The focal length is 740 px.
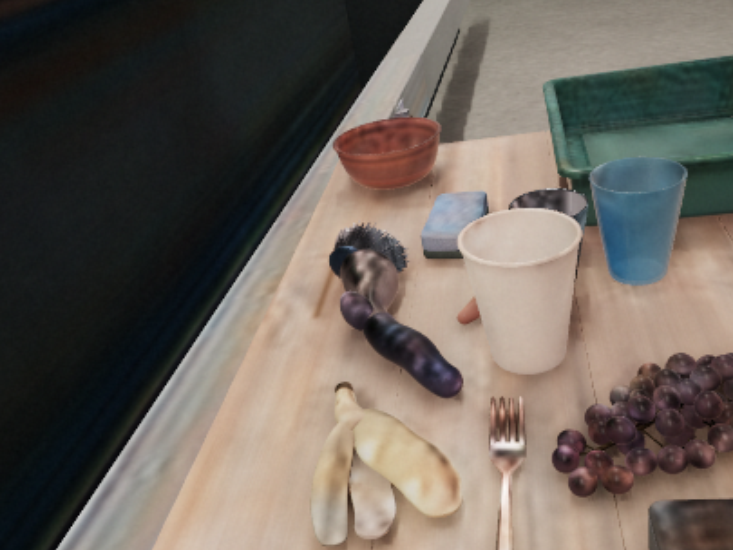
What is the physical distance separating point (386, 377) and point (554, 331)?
0.468 feet

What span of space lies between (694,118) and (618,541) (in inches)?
27.91

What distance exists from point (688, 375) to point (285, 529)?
297mm

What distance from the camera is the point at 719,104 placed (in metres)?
0.975

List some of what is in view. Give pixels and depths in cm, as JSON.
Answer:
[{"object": "dark purple grapes", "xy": [694, 384], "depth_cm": 49.3}, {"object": "red bowl", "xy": [393, 145], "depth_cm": 102.4}, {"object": "blue cup", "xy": [648, 228], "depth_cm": 62.2}, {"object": "white cup", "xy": [529, 299], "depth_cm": 53.3}]

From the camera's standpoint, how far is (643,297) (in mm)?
646

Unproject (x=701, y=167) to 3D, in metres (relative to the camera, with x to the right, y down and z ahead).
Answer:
(0.323, -0.104, 0.715)

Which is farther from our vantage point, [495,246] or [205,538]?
[495,246]

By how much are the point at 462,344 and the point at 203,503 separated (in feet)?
0.812

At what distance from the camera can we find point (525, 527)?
0.454 meters

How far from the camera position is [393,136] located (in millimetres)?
1022

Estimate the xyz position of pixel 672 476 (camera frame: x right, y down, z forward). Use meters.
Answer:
(0.193, 0.128, 0.468)

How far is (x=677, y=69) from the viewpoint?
3.171 ft

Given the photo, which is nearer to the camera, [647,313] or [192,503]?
[192,503]

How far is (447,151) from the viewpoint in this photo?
1.044 meters

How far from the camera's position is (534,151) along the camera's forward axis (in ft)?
3.235

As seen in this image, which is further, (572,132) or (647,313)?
(572,132)

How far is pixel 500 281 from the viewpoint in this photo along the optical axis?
1.739 ft
